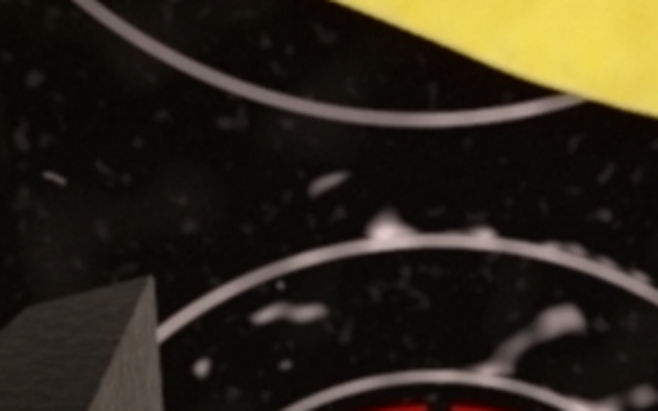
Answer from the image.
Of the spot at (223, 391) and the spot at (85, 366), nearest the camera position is the spot at (85, 366).
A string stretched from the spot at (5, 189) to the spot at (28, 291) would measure 1.1 cm.
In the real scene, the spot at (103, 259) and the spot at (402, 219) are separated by 3.2 cm, point to point.
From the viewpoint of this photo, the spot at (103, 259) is 17.2 cm away.
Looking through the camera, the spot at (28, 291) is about 17.3 cm away.
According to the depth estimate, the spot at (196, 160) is 16.8 cm from the camera.
